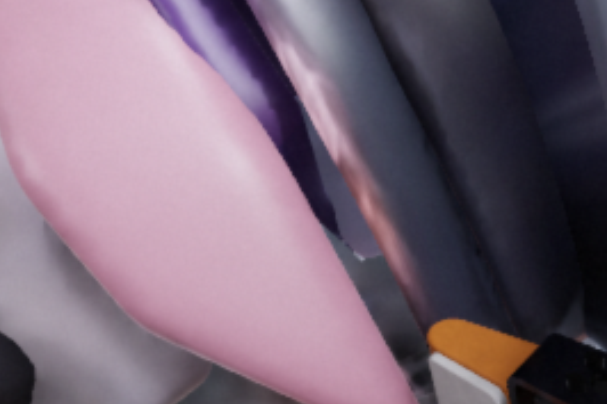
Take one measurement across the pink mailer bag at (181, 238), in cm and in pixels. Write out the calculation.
True span ≈ 6.7 cm
Endpoints: (109, 295), (284, 160)
Span in the image = √((284 − 109)² + (295 − 160)²) = 221 px
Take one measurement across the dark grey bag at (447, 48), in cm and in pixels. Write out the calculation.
True span ≈ 4.1 cm
Endpoints: (394, 74), (499, 23)
Span in the image = √((499 − 394)² + (74 − 23)²) = 117 px
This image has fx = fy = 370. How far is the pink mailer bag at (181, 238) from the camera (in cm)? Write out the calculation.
Distance from the camera = focal length × true span / span in the image = 370 × 6.7 / 221 = 11.2 cm
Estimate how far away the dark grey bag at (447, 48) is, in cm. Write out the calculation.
Distance from the camera = focal length × true span / span in the image = 370 × 4.1 / 117 = 13.0 cm
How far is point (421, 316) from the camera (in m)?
0.15
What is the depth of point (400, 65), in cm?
13.5
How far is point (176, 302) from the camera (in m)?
0.11
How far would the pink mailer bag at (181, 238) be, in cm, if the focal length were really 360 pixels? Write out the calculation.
Distance from the camera = focal length × true span / span in the image = 360 × 6.7 / 221 = 10.9 cm
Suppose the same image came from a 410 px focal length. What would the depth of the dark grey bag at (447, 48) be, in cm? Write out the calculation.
Distance from the camera = focal length × true span / span in the image = 410 × 4.1 / 117 = 14.4 cm
